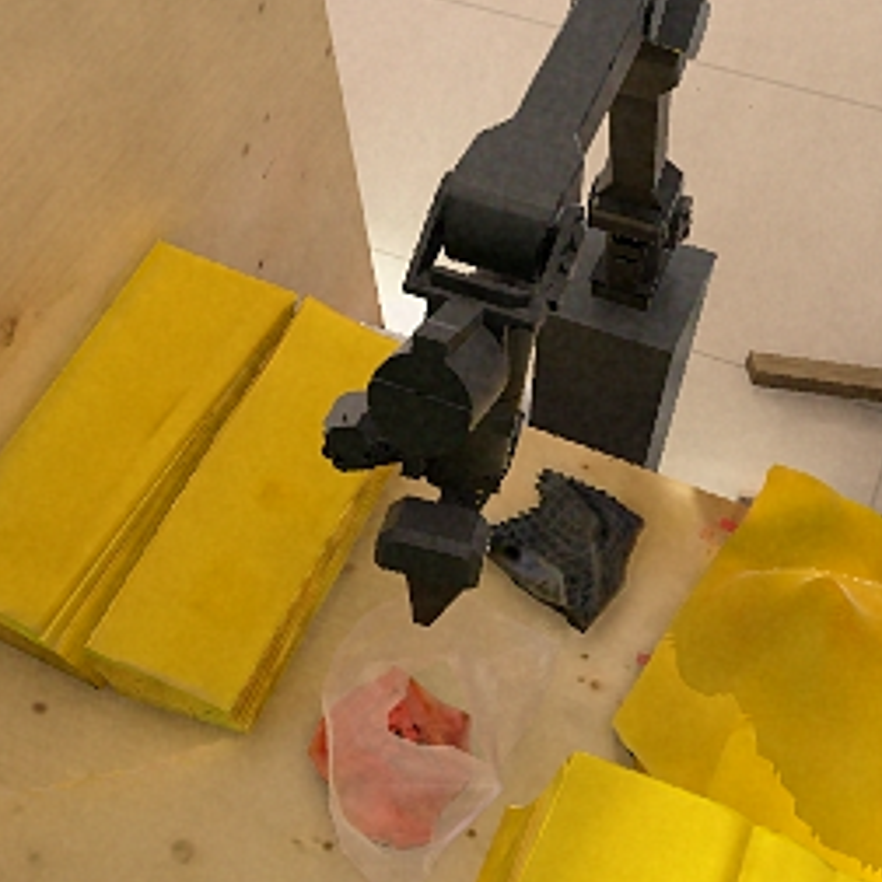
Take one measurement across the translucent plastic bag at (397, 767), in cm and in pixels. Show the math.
Actual size: about 22.1 cm
Edges: (354, 863), (476, 595)
Size in the image = sqrt((476 - 354)^2 + (863 - 595)^2) = 294 px
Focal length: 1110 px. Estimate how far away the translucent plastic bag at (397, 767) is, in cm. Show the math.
Distance from the camera = focal length * actual size / size in the image = 1110 * 22.1 / 294 = 83.4 cm
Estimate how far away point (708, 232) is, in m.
1.700
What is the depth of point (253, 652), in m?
0.831
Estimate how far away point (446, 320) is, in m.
0.556
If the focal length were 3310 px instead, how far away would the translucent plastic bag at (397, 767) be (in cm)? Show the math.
Distance from the camera = focal length * actual size / size in the image = 3310 * 22.1 / 294 = 248.8 cm
